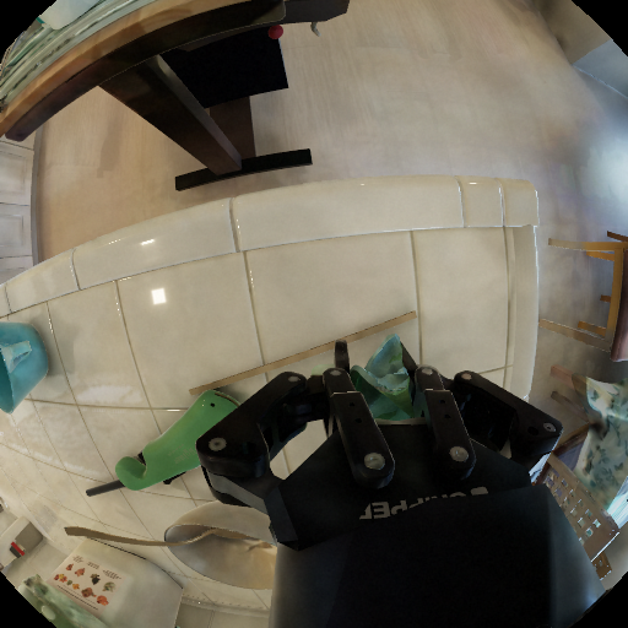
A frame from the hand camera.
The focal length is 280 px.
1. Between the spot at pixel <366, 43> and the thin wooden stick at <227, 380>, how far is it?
1513 mm
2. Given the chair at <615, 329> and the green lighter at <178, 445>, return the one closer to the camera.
the green lighter
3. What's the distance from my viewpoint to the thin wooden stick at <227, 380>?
194 mm
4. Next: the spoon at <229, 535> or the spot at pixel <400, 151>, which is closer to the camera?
the spoon at <229, 535>
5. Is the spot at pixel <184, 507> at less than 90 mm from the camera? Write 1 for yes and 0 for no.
0
